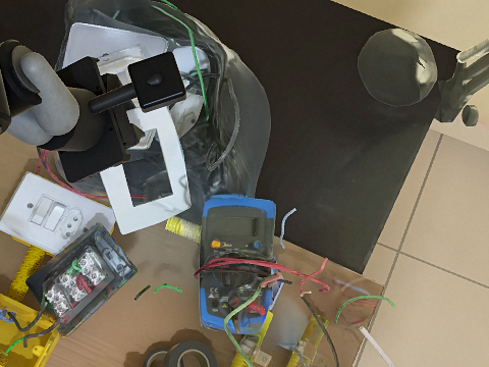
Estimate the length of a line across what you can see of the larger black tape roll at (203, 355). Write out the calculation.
Real size ≈ 4.8 cm
Opposite edges: (167, 353), (212, 353)
Apparent size = 212 − 167 = 45 px
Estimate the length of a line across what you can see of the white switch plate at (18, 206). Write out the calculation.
Real size ≈ 7.0 cm
Opposite edges: (43, 249), (70, 190)
Apparent size = √((70 − 43)² + (249 − 190)²) = 65 px
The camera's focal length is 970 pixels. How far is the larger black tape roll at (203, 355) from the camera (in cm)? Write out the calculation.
Distance from the camera = focal length × real size / apparent size = 970 × 4.8 / 45 = 103.5 cm
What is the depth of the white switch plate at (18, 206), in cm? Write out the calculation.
Distance from the camera = focal length × real size / apparent size = 970 × 7.0 / 65 = 104.5 cm
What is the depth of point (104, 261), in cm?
97.7
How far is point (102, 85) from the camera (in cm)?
87.9
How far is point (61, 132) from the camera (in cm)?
82.8
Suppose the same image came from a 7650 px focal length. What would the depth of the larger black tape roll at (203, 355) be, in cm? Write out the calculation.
Distance from the camera = focal length × real size / apparent size = 7650 × 4.8 / 45 = 816.0 cm
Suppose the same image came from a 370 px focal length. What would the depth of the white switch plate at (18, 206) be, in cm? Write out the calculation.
Distance from the camera = focal length × real size / apparent size = 370 × 7.0 / 65 = 39.8 cm
